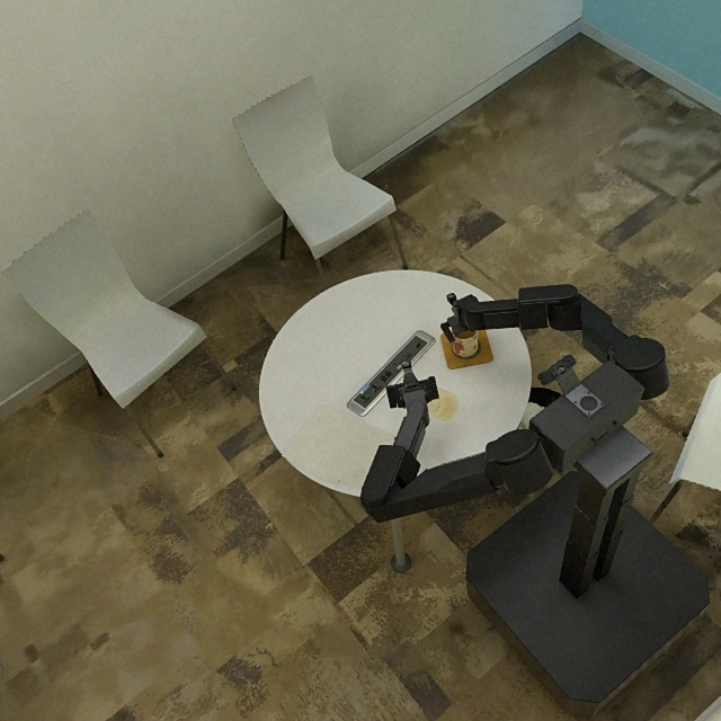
> Could you estimate how far the white chair at (x=61, y=286) is from the camera? Tell me briefly.
It's about 3.05m away.
> Length of the straight line joining the table power strip at (x=420, y=338) and the point at (x=132, y=586)? Tell me briefly.
Approximately 1.53m.
> From the camera, how far is the yellow square coaster at (x=482, y=353)? Tell me briefly.
Around 2.45m.
> Where along the depth axis is the point at (x=608, y=457), counting from the camera? Tell me briefly.
The point at (x=608, y=457) sits about 1.79m away.
> Looking at this photo, what's the depth of the table power strip at (x=420, y=338)? Tell me briefly.
The table power strip at (x=420, y=338) sits about 2.52m away.
